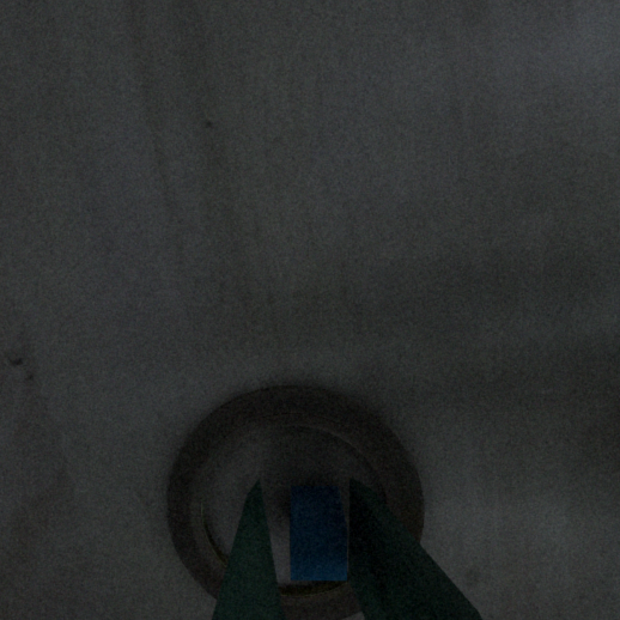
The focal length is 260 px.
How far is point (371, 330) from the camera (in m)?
0.100
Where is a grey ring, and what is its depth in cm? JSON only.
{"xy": [213, 430], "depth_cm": 10.2}
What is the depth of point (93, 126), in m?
0.094
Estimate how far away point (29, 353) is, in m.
0.104
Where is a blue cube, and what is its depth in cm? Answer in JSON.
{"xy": [316, 530], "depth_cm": 8.8}
